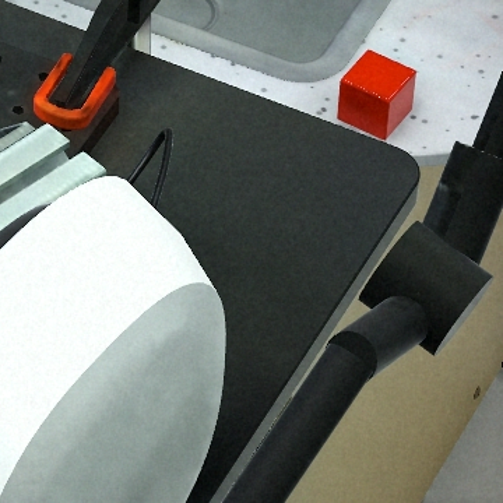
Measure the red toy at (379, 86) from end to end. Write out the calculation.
Actual size ≈ 4.0 cm
Edges: (360, 129), (391, 60)
Apparent size = √((391 − 360)² + (129 − 60)²) = 76 px
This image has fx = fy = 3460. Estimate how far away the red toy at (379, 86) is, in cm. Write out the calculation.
Depth = focal length × actual size ÷ apparent size = 3460 × 4.0 ÷ 76 = 182.1 cm
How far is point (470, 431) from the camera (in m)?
2.41
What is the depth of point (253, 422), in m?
1.49
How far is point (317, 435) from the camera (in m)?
1.31
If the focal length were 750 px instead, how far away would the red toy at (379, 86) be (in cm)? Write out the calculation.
Depth = focal length × actual size ÷ apparent size = 750 × 4.0 ÷ 76 = 39.5 cm
